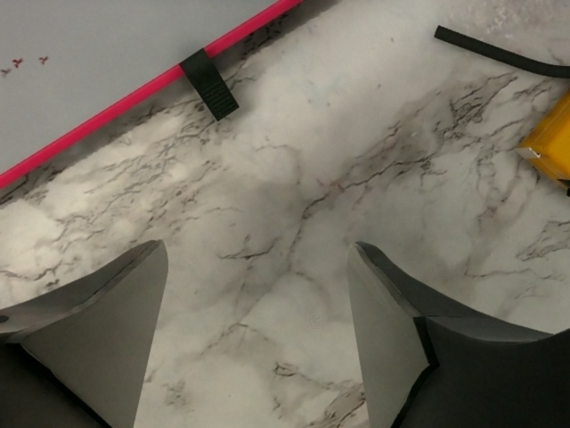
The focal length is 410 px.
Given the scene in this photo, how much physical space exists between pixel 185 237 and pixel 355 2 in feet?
0.490

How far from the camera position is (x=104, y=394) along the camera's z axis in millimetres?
98

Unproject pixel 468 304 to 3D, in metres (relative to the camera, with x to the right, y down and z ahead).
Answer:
(0.105, 0.052, 0.237)

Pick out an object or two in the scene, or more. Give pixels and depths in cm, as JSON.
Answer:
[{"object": "folding whiteboard stand", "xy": [204, 65], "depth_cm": 17.3}]

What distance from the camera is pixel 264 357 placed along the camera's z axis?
0.756 ft

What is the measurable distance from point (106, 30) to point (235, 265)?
12.4 centimetres

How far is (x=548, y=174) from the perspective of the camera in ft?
0.736

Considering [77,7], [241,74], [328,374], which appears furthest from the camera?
[328,374]

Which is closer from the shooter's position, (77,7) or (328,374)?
(77,7)

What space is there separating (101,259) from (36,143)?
68 mm

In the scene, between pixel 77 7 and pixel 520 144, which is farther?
pixel 520 144

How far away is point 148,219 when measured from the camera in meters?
0.215

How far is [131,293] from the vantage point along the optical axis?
0.113m

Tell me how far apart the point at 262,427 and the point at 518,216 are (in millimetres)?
189

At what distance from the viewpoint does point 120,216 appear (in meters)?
0.214

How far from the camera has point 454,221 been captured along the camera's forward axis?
0.229 meters

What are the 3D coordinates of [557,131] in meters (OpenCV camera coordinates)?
(0.136, -0.041, 0.205)

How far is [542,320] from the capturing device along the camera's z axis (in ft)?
0.794
